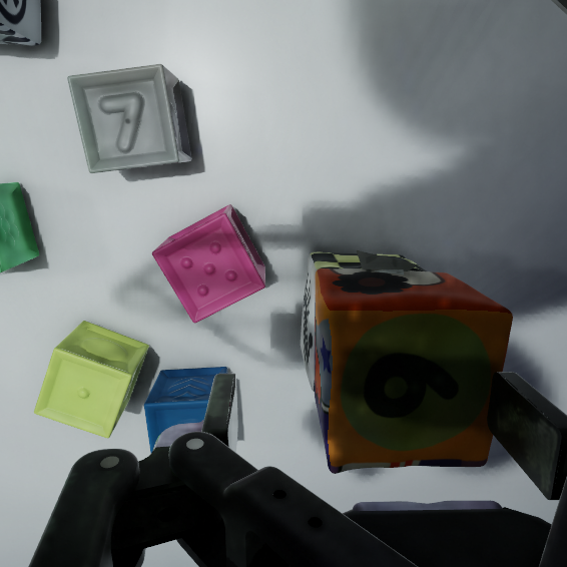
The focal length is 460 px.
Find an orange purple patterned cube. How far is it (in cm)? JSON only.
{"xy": [377, 362], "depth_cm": 19.8}
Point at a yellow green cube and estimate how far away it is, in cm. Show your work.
Position in the image: (95, 401)
Edge pixels: (72, 426), (108, 329)
Apparent span = √((108 - 72)² + (426 - 329)²) = 103 px
Physical span ≈ 7.4 cm
Distance from the camera = focal length · physical span / apparent span = 460 · 7.4 / 103 = 33.0 cm
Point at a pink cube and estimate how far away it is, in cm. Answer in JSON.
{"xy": [205, 284], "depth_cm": 29.8}
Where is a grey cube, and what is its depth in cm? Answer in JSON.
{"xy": [141, 128], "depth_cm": 27.2}
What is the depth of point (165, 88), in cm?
26.1
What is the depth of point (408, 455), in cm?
20.7
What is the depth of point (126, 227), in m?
0.337
